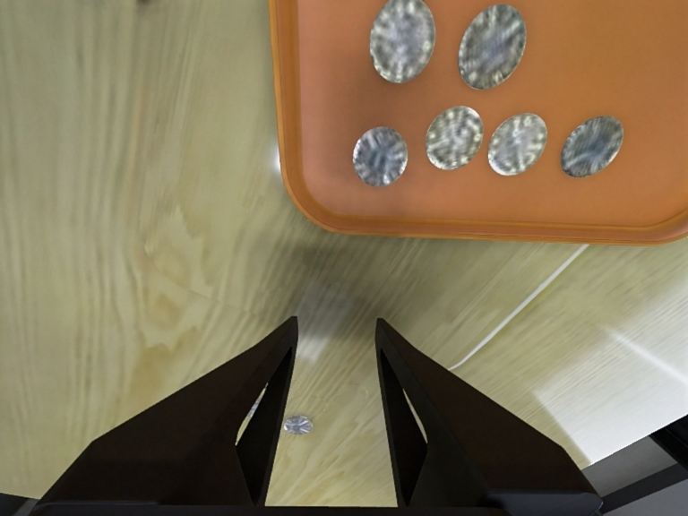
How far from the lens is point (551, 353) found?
15.9 cm

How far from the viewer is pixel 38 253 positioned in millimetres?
123

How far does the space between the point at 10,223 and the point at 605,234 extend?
0.315m

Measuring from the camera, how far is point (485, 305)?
0.140 meters

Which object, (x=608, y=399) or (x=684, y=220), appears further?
(x=608, y=399)

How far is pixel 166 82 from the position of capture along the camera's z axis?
0.091 m

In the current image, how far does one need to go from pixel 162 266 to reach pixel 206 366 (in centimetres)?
8.4

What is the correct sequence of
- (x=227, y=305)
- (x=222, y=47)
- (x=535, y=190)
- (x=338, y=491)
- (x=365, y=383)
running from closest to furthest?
(x=222, y=47)
(x=535, y=190)
(x=227, y=305)
(x=365, y=383)
(x=338, y=491)

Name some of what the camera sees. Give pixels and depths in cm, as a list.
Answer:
- silver coin (295,426): 19.0 cm

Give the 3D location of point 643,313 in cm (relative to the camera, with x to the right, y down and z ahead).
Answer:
(20.0, 3.7, 14.4)

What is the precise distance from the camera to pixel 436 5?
80 mm

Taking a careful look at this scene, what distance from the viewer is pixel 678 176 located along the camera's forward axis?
0.106 metres

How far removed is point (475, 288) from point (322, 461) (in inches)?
9.08

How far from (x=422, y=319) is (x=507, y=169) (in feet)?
0.316

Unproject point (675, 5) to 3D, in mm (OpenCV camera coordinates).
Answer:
(124, -95, 81)

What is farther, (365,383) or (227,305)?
(365,383)

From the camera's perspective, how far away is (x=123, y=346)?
15.2 centimetres

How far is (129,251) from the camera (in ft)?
0.402
